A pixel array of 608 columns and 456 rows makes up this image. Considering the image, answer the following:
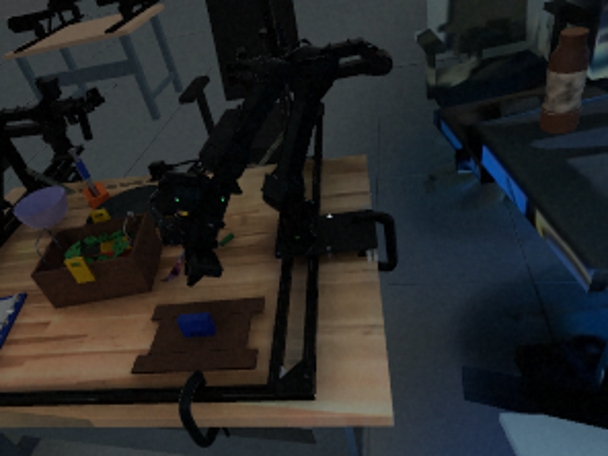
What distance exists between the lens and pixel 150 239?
101.4 centimetres

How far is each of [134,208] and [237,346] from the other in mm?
638

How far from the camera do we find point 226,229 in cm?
109.8

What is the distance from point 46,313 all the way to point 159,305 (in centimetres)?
29.0

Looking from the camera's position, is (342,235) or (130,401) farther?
(342,235)

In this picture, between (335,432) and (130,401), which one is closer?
(130,401)

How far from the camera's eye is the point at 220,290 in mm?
930

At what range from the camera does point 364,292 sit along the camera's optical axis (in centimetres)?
86.1

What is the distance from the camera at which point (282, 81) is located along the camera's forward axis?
2.546 ft

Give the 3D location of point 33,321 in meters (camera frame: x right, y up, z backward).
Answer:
(-0.601, -0.208, -0.953)

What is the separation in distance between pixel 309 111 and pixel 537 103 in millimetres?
599

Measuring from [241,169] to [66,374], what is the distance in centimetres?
51.4

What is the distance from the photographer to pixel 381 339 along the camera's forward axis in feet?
2.534

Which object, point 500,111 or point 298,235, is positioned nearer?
point 298,235

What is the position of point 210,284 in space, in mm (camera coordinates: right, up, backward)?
(-200, -121, -951)

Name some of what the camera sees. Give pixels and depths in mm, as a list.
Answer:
- brown wooden board (183, 344): 816 mm
- light purple bowl (44, 206): 1308 mm
- box (70, 292): 944 mm

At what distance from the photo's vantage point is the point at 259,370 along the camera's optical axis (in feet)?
2.497

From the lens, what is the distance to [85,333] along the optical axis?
0.897 meters
